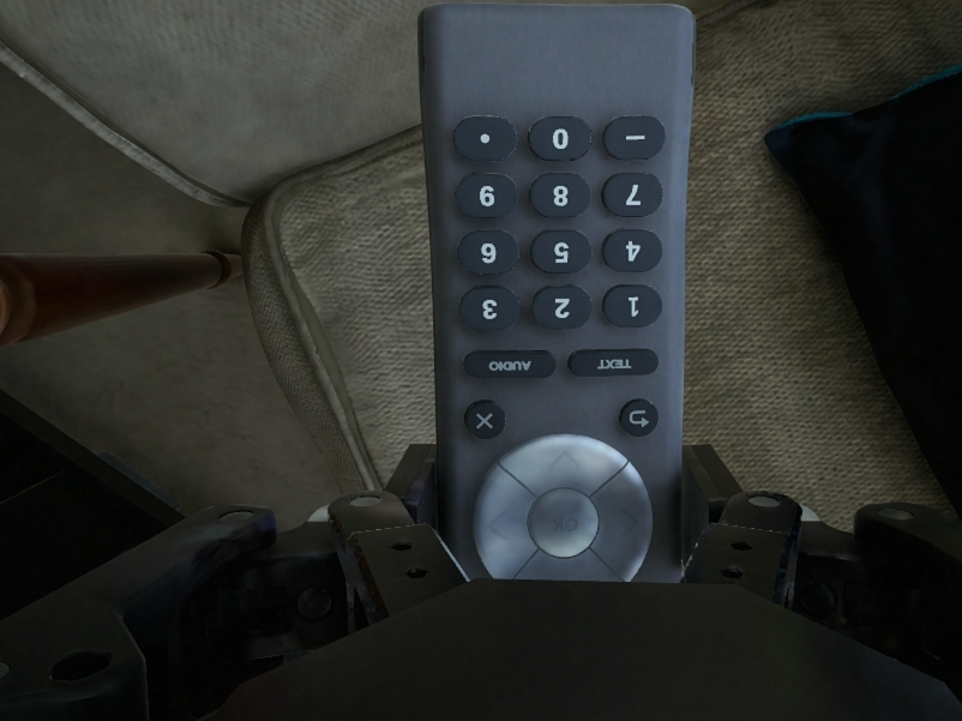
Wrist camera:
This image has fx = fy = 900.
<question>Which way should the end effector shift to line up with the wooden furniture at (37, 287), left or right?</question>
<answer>Left</answer>
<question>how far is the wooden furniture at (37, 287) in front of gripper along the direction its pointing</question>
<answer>Around 30.1 cm</answer>
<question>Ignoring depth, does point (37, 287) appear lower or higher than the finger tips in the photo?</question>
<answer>Higher</answer>
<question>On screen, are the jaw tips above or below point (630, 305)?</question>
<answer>Below</answer>
